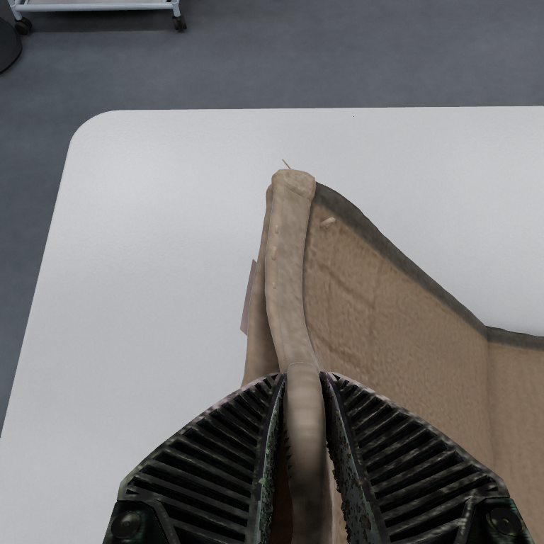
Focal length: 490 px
Distance of the spot at (81, 365) from the lens? I'd say 13 inches.
Distance of the spot at (314, 258) from the lens? I'd say 7 inches.
Distance of the spot at (348, 346) from the lens? I'd say 8 inches.
Distance of the spot at (519, 398) from the lens? I'd say 12 inches.
Distance of the spot at (11, 246) from the lens? I'd say 52 inches.
Distance of the spot at (295, 534) from the lens? I'd say 5 inches.
Give the depth of the spot at (1, 462) relative to the camera. Close to 12 inches.
